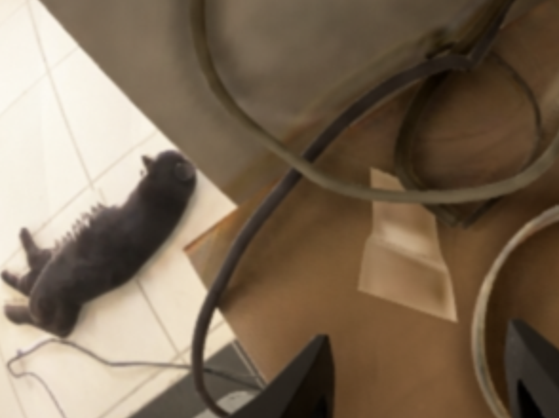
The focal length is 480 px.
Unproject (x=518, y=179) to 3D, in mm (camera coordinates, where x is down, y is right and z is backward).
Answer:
(-9, 72, -131)

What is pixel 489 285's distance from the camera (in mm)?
124

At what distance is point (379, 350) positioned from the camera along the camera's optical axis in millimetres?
140

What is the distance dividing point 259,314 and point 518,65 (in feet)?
0.433

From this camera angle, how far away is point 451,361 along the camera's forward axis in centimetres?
13.2

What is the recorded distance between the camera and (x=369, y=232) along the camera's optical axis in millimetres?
153

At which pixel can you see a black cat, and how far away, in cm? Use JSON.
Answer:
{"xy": [120, 251], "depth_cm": 94.6}

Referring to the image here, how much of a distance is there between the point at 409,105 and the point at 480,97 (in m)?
0.028

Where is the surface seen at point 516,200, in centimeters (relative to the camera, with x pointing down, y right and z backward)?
(-0.3, 7.7, -14.3)

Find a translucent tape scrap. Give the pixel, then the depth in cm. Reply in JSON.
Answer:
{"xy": [405, 278], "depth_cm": 14.3}

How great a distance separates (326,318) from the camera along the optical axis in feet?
0.484

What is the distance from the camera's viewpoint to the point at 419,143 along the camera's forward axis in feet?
0.523

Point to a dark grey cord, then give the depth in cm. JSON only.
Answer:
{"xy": [348, 120], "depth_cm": 14.4}

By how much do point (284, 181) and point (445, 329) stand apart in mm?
68

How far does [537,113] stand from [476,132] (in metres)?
0.023

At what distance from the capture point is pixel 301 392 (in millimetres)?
85

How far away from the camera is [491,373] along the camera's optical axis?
12.7 cm

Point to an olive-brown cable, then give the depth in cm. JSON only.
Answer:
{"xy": [483, 19], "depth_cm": 15.4}
